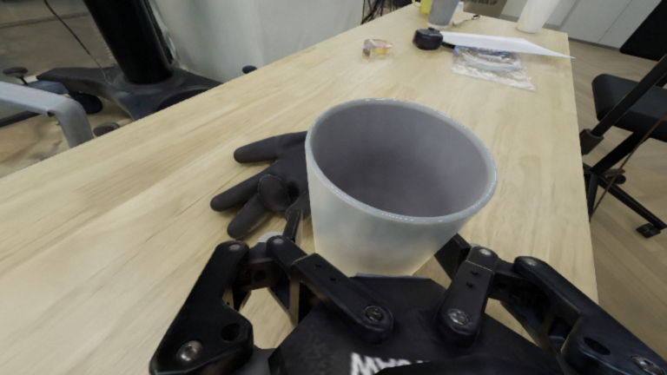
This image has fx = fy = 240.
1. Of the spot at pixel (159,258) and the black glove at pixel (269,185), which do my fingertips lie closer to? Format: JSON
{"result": "black glove"}
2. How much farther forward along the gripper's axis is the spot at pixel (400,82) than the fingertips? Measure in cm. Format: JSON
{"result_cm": 32.6}
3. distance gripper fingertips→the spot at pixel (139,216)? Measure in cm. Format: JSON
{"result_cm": 20.4}
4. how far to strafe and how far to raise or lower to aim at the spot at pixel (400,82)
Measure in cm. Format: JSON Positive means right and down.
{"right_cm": 10.9, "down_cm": -11.9}
